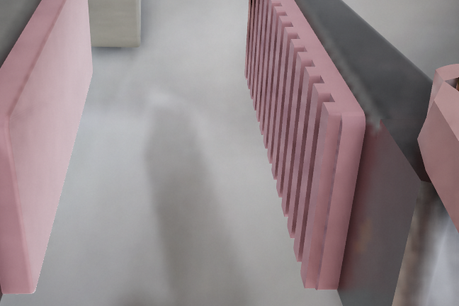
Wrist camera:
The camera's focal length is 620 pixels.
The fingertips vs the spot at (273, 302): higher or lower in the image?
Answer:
The fingertips are higher in the image.
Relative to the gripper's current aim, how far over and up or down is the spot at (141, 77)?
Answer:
Just 0.7cm left and 2.9cm down.
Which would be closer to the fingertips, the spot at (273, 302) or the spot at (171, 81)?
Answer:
The spot at (171, 81) is nearer.
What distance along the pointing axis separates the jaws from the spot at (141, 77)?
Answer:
Looks like 4.7cm.
